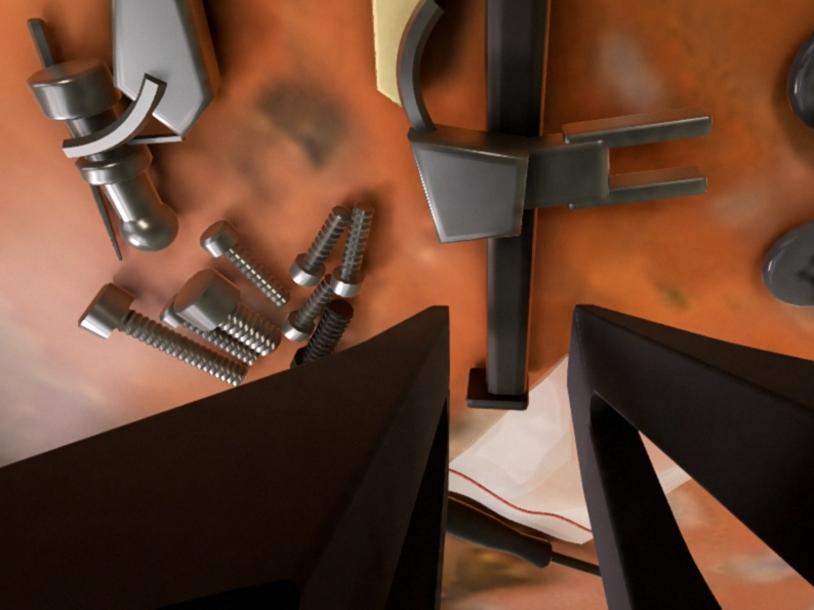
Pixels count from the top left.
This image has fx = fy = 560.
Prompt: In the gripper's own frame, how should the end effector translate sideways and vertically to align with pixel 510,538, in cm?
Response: 0.4 cm to the right / 6.6 cm down

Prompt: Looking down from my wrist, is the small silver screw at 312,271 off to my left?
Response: yes

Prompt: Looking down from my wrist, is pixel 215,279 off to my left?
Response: yes

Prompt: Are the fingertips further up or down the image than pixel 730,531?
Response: up

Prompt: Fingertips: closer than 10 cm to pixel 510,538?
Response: yes

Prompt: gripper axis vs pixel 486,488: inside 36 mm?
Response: no

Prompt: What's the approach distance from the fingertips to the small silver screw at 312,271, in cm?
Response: approx. 0.5 cm

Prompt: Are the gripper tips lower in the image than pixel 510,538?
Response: no

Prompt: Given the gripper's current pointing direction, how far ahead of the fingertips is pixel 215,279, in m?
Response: approx. 0.007 m

